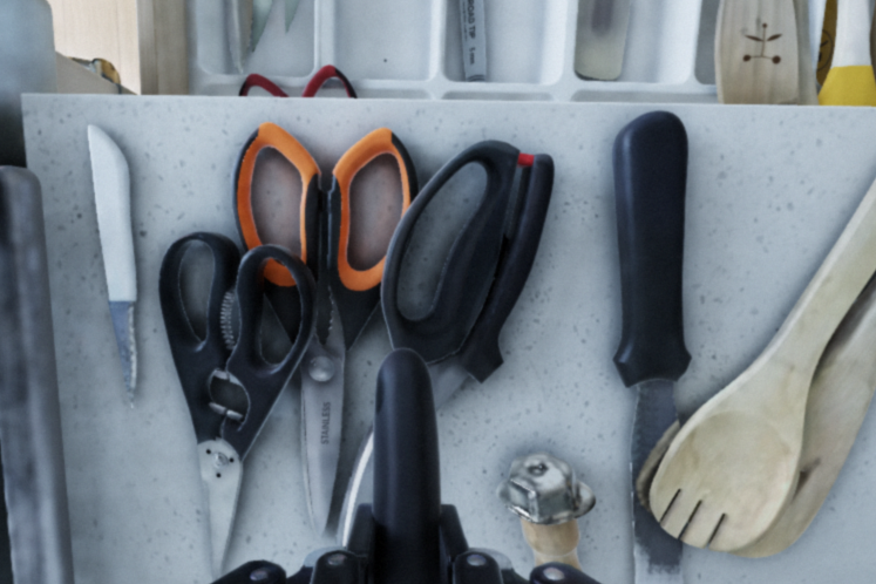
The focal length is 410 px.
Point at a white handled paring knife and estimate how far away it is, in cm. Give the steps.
Position in the image: (106, 155)
Edges: (106, 133), (135, 388)
Span in the image = sqrt((135 - 106)^2 + (388 - 133)^2) = 257 px
Physical span ≈ 13.1 cm
Depth = focal length * physical span / span in the image = 410 * 13.1 / 257 = 20.9 cm
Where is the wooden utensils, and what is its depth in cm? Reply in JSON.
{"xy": [753, 452], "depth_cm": 21.2}
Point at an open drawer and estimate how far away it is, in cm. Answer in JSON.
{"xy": [158, 9], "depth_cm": 26.9}
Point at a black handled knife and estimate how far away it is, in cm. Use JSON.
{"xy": [644, 187], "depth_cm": 19.0}
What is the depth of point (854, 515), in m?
0.23
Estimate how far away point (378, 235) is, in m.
0.21
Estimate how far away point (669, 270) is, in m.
0.20
